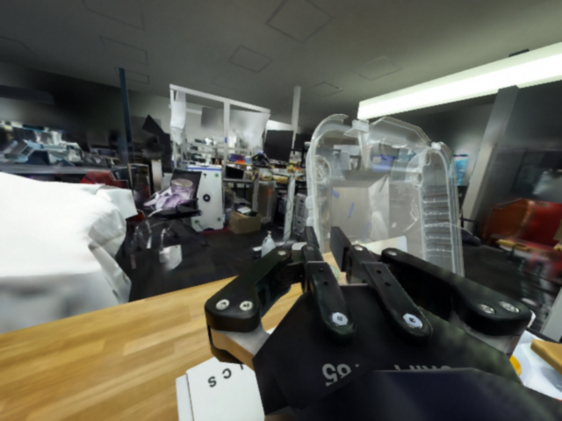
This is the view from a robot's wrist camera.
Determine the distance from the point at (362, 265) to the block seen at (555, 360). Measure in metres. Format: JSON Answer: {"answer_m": 0.275}
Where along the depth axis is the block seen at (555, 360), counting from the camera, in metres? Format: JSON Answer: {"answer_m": 0.185}
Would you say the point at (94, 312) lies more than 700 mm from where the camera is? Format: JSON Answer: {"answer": false}
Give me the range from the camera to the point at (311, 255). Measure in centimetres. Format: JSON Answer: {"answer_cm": 11.2}
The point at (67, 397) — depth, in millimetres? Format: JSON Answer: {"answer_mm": 259}
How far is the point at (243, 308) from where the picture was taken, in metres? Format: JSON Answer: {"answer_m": 0.075}
